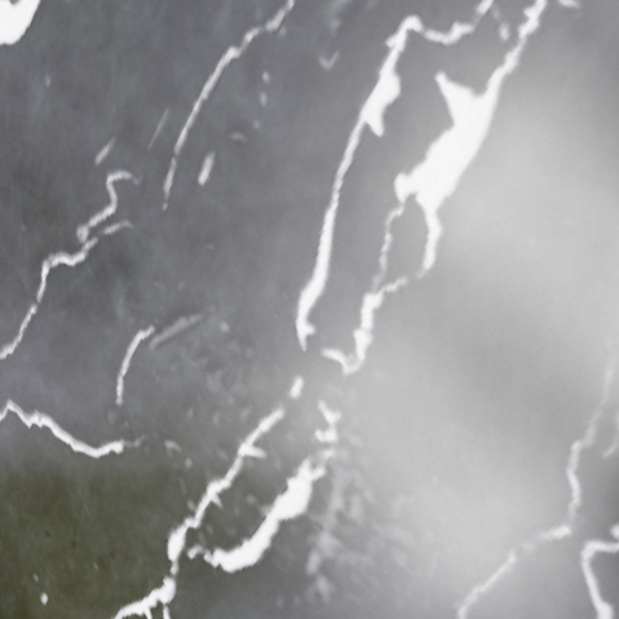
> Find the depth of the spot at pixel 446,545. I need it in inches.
I'd estimate 3.9 inches.
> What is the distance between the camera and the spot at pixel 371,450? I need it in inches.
Depth: 4.2 inches.
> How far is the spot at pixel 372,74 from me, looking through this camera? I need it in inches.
It's about 4.3 inches away.
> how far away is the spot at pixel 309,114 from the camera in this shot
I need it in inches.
Roughly 4.5 inches from the viewpoint.
